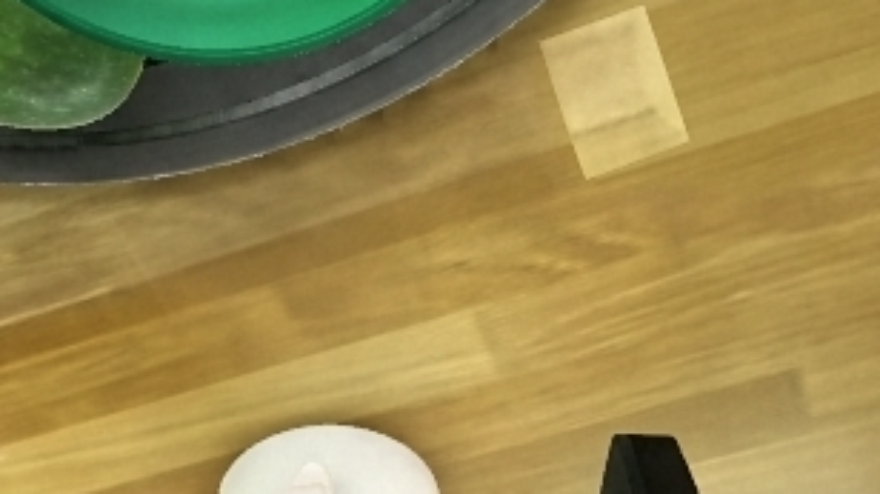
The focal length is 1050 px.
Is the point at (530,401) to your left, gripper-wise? No.
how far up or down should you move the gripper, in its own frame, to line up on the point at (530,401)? Down 11.0 centimeters.
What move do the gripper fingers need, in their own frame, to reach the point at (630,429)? Right 9.9 centimeters, down 12.1 centimeters, forward 10.9 centimeters.
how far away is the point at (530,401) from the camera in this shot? 28.9 centimeters.
